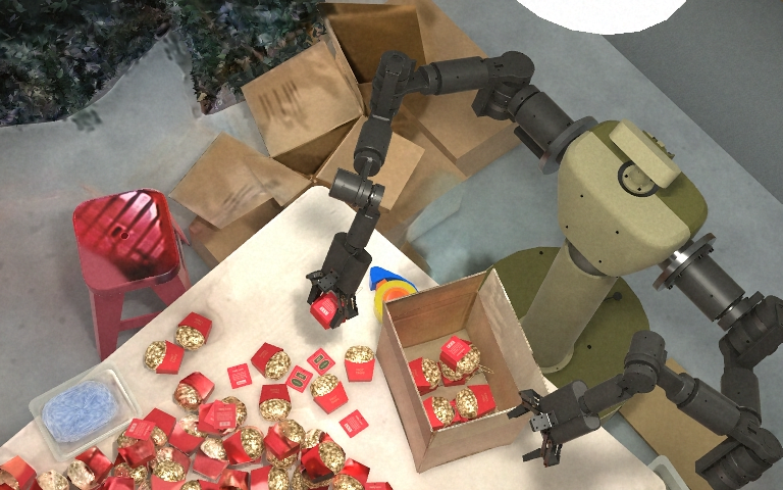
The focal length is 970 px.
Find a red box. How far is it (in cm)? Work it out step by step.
Position in the image: (274, 441)
Edges: (271, 453), (299, 424)
Span in pixels = sqrt((299 - 271)^2 + (453 - 424)^2) = 40 px
Actual span: about 8.8 cm
Distance from the camera = focal length * actual span / span in pixels = 970 * 8.8 / 40 = 213.4 cm
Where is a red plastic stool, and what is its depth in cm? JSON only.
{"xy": [143, 237], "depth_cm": 282.7}
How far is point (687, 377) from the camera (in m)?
1.706
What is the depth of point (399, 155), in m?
3.067
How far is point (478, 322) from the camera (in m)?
2.333
